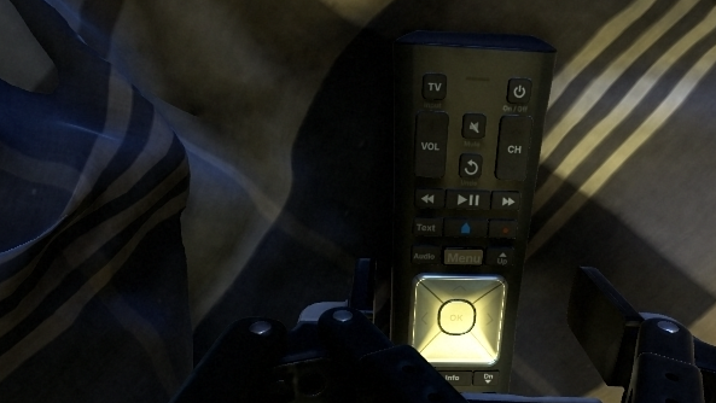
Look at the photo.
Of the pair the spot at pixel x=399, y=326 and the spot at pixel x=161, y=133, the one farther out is the spot at pixel x=399, y=326.
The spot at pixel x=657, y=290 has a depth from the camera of seventeen centimetres.
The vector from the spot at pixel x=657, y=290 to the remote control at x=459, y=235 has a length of eight centimetres.
